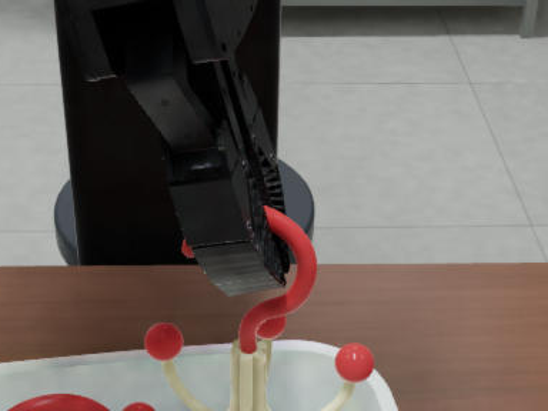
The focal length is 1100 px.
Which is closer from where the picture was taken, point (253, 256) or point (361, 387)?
point (253, 256)

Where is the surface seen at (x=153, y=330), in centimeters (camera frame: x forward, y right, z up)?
(54.9, -6.0, -6.2)

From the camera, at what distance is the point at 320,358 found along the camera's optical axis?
60.8 centimetres

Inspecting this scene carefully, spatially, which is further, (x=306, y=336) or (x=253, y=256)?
(x=306, y=336)

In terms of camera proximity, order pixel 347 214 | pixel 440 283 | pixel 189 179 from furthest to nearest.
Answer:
pixel 347 214, pixel 440 283, pixel 189 179

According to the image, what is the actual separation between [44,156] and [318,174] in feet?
1.897

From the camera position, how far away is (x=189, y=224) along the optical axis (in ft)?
1.443

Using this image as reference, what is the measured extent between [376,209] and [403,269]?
1402 millimetres

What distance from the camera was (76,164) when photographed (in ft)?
2.550

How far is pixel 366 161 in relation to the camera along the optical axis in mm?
2328

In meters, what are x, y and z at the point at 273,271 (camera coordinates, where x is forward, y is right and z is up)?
(0.462, 0.000, -0.028)

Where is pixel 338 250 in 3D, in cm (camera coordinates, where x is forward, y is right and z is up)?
(206.0, 12.1, -8.4)

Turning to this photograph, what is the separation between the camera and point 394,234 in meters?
2.107

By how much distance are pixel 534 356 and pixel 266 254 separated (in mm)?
312

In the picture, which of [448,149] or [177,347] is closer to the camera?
[177,347]

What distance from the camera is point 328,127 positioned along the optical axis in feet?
8.027

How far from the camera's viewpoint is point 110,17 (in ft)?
1.321

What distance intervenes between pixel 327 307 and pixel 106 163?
0.608 feet

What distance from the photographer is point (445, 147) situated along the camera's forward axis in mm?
2384

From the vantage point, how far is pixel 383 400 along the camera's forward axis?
577 mm

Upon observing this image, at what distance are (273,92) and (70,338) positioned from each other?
0.214m

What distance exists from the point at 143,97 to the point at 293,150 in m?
1.964

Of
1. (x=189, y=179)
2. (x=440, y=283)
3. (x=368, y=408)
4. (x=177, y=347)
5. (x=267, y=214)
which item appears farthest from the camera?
(x=440, y=283)
